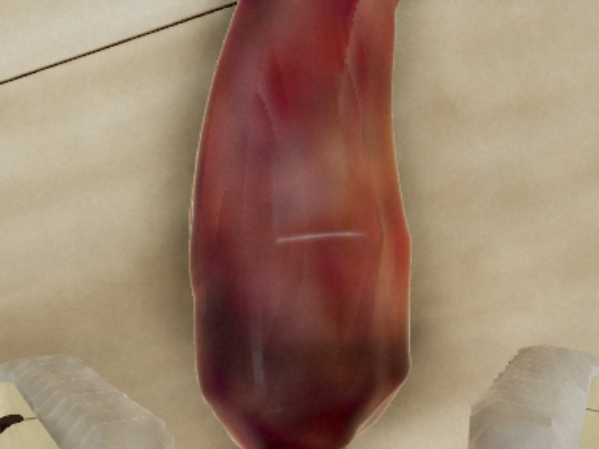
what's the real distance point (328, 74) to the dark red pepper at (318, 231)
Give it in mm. 31
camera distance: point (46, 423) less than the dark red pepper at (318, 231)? Yes
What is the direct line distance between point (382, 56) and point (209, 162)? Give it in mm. 42
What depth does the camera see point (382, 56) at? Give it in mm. 140
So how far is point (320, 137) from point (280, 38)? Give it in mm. 21
